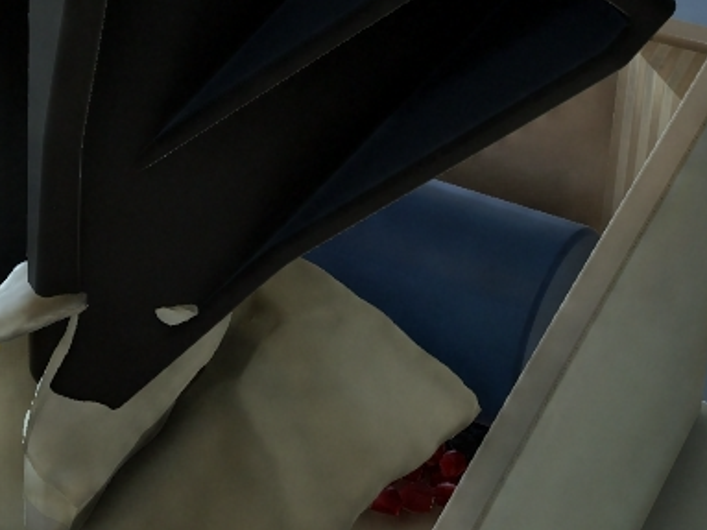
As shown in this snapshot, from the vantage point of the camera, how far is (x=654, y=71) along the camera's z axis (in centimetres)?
41.7

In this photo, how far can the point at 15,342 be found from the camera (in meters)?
0.373

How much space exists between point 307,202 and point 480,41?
0.026m

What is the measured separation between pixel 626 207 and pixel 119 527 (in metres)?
0.072

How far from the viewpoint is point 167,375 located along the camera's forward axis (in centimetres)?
36.0

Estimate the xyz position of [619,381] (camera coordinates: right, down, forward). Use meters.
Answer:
(0.032, 0.014, 0.396)

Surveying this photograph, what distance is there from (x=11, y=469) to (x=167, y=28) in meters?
0.071

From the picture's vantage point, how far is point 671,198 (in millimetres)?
396

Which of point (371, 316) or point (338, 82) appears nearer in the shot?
point (338, 82)

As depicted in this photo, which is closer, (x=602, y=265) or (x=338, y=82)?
(x=338, y=82)

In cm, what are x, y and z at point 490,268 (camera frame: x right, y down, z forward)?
(1.8, 0.0, 42.0)

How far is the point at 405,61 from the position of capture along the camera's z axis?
34.0cm

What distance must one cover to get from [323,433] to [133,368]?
3.8 centimetres

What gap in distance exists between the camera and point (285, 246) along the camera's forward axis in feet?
1.140

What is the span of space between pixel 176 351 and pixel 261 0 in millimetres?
47

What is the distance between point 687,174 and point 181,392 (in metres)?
0.071

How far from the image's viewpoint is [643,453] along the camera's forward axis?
42.4 centimetres

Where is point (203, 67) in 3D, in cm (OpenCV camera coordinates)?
(-1.5, -2.0, 33.1)

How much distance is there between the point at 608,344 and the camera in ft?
1.260

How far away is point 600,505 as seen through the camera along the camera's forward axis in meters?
0.405
